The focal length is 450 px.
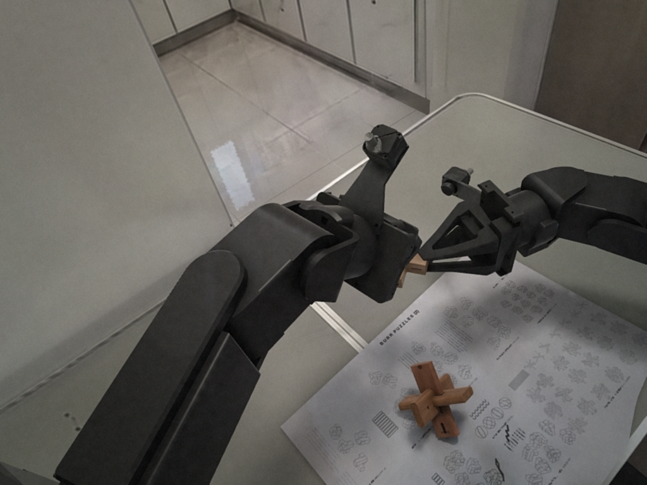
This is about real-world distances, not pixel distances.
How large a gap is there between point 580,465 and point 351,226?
39.1 cm

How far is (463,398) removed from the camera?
0.494 meters

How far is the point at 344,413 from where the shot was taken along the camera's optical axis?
22.50 inches

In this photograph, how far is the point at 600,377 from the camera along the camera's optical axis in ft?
1.801

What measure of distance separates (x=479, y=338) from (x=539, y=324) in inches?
3.32

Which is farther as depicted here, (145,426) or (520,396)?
(520,396)

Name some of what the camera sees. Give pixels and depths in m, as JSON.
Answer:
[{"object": "brown wooden cross burr puzzle", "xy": [423, 381], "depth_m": 0.532}]

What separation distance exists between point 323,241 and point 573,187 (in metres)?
0.324

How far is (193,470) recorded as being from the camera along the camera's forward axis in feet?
0.825

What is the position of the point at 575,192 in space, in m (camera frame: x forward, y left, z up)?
(0.477, -0.269, 0.054)

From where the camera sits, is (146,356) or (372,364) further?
(372,364)

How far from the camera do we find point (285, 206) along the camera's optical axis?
35.6 centimetres

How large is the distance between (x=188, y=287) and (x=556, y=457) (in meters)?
0.462

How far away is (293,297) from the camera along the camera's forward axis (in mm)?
312

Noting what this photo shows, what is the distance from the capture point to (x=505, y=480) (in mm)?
495

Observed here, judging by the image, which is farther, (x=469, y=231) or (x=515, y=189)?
(x=515, y=189)

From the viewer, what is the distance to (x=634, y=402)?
0.524 meters

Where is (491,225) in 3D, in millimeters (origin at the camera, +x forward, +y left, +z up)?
(468, -176, 18)
